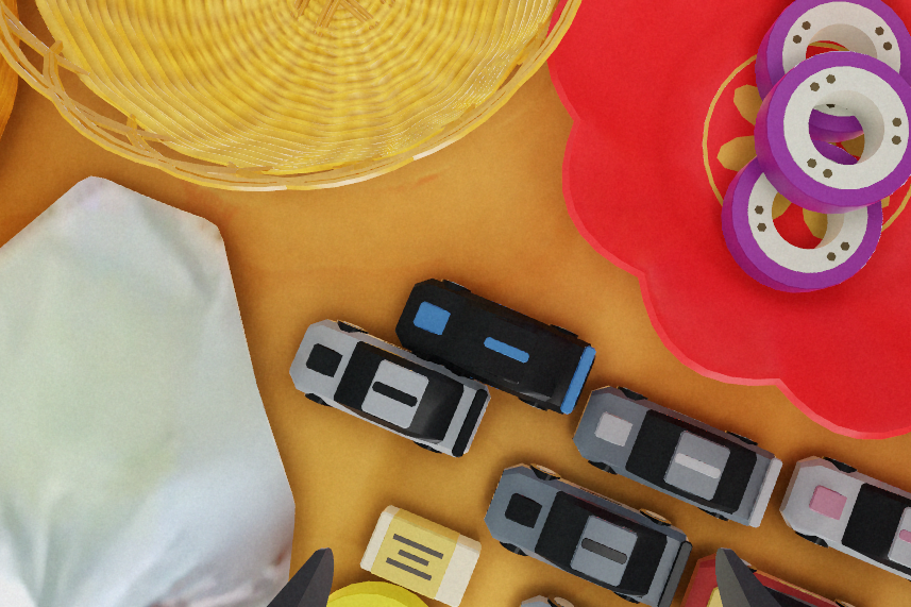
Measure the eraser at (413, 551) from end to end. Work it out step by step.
Physical size: about 3.6 cm
Endpoints: (372, 534), (470, 576)
Apparent size = sqrt((470 - 372)^2 + (576 - 534)^2) = 107 px
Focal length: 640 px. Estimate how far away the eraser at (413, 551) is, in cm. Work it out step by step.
Depth = focal length * physical size / apparent size = 640 * 3.6 / 107 = 21.5 cm
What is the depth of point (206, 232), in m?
0.22
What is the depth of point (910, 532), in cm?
20.7
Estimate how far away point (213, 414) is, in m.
0.19
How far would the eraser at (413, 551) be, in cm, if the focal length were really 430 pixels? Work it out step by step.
Depth = focal length * physical size / apparent size = 430 * 3.6 / 107 = 14.5 cm
